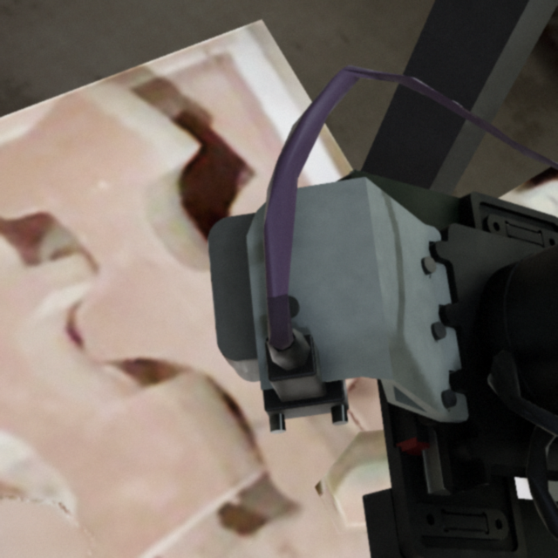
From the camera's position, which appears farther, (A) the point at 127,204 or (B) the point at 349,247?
(A) the point at 127,204

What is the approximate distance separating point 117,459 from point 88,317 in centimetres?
5.6

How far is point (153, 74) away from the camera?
0.573m

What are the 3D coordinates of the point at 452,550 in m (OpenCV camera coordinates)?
(0.049, 0.077, 0.392)

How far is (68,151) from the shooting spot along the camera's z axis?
55.1 centimetres

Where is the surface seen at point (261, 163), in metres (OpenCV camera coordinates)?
(-0.007, -0.047, 0.566)

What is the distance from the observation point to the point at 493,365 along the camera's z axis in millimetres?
381

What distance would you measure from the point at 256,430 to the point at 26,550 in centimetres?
9.5

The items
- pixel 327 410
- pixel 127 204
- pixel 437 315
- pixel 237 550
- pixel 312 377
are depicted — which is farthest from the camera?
pixel 127 204

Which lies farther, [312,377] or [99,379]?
[99,379]

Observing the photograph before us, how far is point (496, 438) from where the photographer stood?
394 millimetres

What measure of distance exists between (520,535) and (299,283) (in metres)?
0.113

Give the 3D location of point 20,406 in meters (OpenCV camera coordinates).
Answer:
(-0.094, 0.047, 0.504)

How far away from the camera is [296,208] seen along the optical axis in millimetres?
373

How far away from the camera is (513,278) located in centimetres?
40.5

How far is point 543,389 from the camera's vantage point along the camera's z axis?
0.392m

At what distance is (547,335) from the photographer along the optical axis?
0.387 metres

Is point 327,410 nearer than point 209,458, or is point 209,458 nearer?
point 327,410

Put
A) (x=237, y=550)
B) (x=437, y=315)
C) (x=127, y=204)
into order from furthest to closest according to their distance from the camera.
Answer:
1. (x=127, y=204)
2. (x=237, y=550)
3. (x=437, y=315)

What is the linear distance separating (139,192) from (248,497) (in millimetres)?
130

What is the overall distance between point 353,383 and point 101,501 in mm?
108

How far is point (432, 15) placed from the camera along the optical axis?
67.1cm
